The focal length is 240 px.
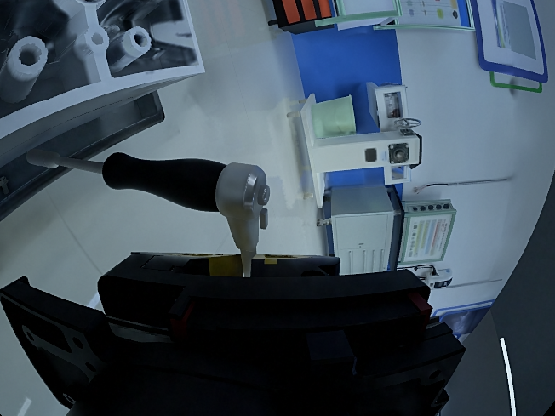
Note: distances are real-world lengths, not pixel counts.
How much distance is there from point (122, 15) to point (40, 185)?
0.574 ft

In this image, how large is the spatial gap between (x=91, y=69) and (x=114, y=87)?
1.9 centimetres

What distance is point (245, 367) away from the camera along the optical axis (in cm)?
3.0

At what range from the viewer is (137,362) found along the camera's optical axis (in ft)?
0.09

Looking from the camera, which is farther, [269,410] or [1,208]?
[1,208]

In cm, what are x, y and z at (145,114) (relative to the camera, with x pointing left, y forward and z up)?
(20.9, 32.1, 14.5)

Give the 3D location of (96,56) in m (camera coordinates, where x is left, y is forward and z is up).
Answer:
(0.100, 0.088, 0.082)

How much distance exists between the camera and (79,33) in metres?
0.08

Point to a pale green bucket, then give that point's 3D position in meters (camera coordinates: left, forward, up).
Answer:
(333, 115), at (-0.400, 1.598, 0.656)

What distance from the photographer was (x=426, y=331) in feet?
0.12

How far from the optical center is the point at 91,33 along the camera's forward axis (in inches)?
3.11

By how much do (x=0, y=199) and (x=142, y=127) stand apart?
21.4 centimetres

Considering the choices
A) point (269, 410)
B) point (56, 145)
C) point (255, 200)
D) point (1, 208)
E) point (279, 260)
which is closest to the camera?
point (269, 410)

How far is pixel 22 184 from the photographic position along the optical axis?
15.2 cm

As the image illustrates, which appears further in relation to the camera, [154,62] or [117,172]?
[154,62]

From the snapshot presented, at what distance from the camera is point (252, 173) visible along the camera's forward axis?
0.279ft

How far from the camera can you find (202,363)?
2.9 cm

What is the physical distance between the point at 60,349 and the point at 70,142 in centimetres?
30.0

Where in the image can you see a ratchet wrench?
[223,181]
